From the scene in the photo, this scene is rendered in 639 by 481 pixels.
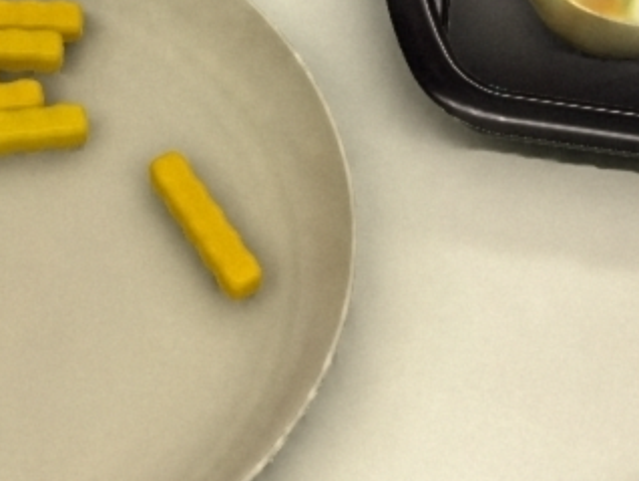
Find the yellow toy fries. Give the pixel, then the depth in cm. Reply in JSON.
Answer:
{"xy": [69, 25], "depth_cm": 59.9}

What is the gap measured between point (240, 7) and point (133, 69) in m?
0.044

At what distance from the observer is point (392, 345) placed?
57.0 cm

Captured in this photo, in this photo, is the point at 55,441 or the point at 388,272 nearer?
the point at 55,441

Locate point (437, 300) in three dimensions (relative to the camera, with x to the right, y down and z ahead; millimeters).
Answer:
(37, 19, 580)

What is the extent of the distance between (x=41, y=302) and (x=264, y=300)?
0.223 ft

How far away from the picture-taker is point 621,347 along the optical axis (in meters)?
0.579

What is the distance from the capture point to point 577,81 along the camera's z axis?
0.629m

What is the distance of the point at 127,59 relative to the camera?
2.003ft

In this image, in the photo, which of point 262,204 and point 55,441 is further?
point 262,204

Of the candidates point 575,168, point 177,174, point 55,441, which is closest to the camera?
point 55,441

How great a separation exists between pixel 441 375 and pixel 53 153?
0.142 metres

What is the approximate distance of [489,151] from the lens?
0.613m

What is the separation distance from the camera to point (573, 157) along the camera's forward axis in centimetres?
61.5

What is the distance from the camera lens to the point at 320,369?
521mm

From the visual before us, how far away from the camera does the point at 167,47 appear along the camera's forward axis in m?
0.609

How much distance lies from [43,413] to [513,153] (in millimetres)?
180

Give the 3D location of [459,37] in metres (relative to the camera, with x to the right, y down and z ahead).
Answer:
(0.048, -0.070, 0.635)
